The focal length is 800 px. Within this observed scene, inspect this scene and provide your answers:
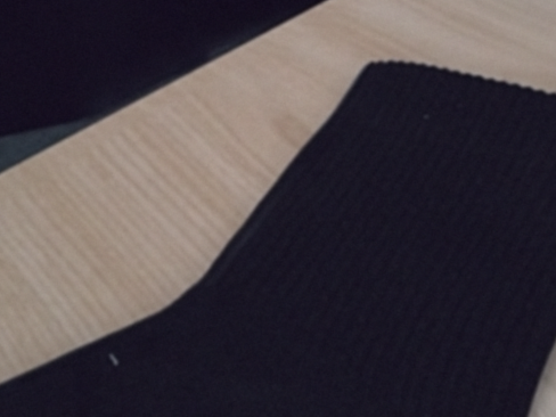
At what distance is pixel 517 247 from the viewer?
0.167m

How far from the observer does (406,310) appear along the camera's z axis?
163 millimetres

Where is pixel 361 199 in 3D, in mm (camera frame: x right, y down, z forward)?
(19, -2, 185)

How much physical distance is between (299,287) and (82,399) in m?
0.049

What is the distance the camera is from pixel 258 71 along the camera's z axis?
23.4cm

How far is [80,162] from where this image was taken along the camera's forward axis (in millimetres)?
214

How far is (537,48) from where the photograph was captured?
227 mm

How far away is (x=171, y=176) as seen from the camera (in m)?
0.206

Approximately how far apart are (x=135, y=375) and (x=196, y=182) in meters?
0.060

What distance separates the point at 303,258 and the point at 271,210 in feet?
0.053

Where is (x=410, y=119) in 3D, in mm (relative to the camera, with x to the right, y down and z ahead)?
(32, -22, 200)

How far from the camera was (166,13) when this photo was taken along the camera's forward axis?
1.228 metres

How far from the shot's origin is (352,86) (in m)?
0.215

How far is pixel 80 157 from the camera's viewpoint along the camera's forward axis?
0.215m

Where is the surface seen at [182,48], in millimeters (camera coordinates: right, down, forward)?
(-154, -258, 1283)
